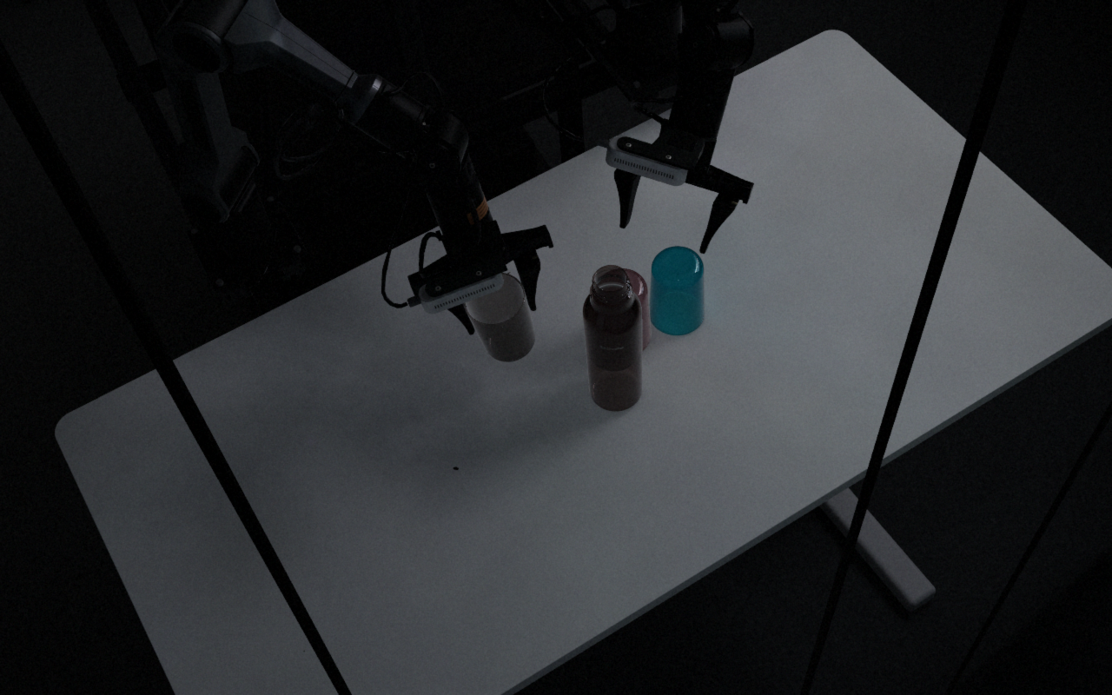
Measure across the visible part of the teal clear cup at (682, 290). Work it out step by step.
True span ~ 6.6 cm
Edge pixels: (649, 290), (704, 290)
Span in pixels = 704 - 649 = 55 px
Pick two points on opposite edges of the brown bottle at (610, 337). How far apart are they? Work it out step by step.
True span ~ 6.4 cm
Edge pixels: (584, 338), (641, 337)
Span in pixels = sqrt((641 - 584)**2 + (338 - 337)**2) = 57 px
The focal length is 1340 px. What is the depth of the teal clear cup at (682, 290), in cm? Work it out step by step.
Depth = focal length * true span / span in pixels = 1340 * 6.6 / 55 = 160.8 cm
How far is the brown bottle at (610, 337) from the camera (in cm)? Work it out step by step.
Depth = focal length * true span / span in pixels = 1340 * 6.4 / 57 = 150.5 cm
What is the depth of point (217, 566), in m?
1.513
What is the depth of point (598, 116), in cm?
290.4
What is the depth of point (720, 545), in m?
1.490
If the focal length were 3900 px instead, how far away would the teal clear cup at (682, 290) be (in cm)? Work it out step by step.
Depth = focal length * true span / span in pixels = 3900 * 6.6 / 55 = 468.0 cm
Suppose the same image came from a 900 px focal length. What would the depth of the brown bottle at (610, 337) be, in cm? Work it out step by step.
Depth = focal length * true span / span in pixels = 900 * 6.4 / 57 = 101.1 cm
